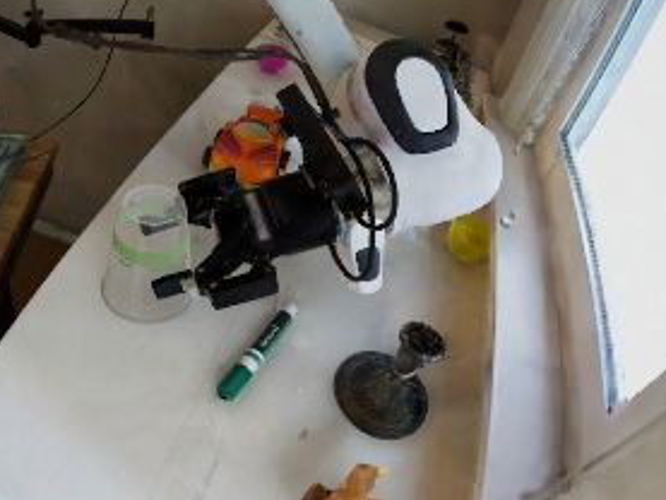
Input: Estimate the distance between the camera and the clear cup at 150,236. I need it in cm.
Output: 42.0cm
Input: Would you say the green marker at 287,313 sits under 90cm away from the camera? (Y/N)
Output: Y
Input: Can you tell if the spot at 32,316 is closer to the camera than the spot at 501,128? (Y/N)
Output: Y
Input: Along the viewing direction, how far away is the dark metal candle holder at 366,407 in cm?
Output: 47.5cm
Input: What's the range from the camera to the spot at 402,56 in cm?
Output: 46.8cm
